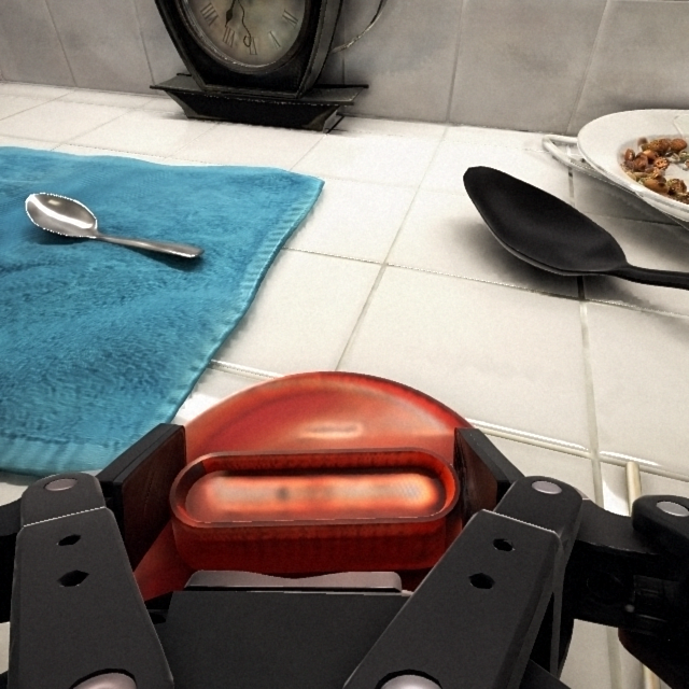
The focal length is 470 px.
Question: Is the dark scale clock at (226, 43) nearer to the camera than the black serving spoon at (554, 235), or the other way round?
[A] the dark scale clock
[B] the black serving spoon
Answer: B

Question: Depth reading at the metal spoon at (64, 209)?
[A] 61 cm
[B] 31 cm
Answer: B

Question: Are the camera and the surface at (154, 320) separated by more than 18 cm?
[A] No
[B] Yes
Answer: B

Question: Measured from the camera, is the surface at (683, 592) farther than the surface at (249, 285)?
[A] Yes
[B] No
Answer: B

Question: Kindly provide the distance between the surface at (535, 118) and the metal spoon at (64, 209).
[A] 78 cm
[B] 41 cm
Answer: B

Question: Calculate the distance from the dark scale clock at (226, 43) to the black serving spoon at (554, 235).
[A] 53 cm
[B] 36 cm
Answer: B

